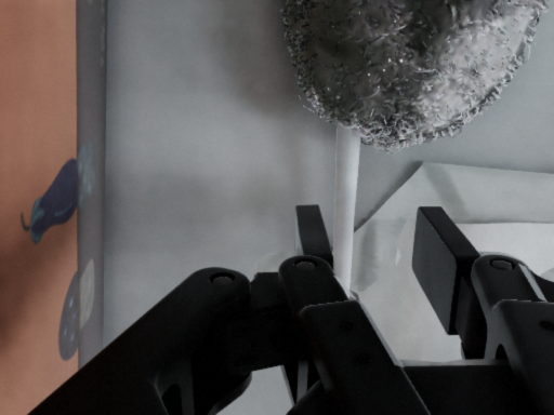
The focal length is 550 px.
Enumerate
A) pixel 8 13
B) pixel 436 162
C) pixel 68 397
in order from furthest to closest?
pixel 436 162
pixel 8 13
pixel 68 397

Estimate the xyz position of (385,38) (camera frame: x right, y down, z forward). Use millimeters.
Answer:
(30, -47, 152)

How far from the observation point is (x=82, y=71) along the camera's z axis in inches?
6.62

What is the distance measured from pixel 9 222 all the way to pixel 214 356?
0.186 feet

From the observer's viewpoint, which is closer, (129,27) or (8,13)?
(8,13)

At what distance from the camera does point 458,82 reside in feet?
0.52

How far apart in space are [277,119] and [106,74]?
6.4cm

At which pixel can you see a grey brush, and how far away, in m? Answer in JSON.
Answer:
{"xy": [432, 92], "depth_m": 0.160}

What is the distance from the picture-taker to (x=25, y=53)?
12.5 cm

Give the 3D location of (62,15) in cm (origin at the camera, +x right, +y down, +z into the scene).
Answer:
(-5.7, -5.1, 14.5)

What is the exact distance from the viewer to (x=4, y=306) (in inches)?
5.07

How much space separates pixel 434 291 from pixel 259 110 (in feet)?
0.31

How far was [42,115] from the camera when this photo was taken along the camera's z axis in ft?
0.46

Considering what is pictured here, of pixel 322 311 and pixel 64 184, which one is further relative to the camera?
pixel 64 184

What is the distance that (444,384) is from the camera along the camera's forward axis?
0.09 m

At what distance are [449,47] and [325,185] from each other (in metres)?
0.08

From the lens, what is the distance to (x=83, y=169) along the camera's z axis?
0.593 ft

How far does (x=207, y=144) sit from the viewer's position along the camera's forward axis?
208 millimetres
